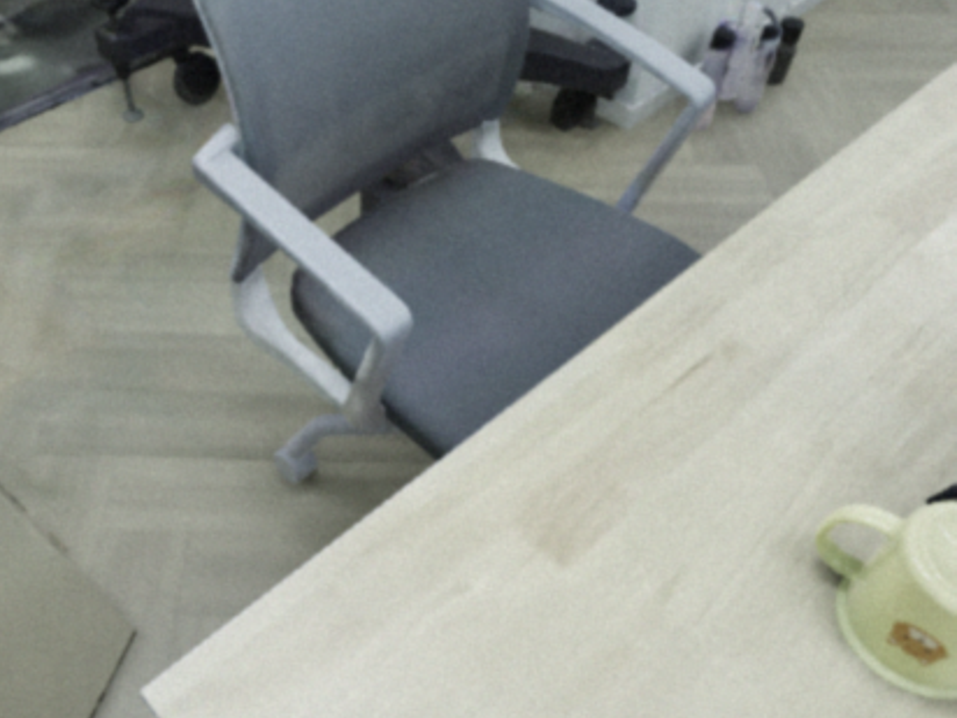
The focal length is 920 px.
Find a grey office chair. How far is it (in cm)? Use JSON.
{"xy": [291, 59], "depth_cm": 95.9}
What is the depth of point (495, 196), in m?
1.237
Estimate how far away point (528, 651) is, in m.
0.574
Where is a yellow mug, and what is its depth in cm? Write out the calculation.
Location: (888, 623)
Endpoints: (886, 511), (886, 680)
Size in the image = 680 - 511 = 169 px
Physical size ≈ 10.5 cm
Distance = focal length × physical size / size in the image = 920 × 10.5 / 169 = 57.2 cm
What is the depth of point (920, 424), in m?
0.694
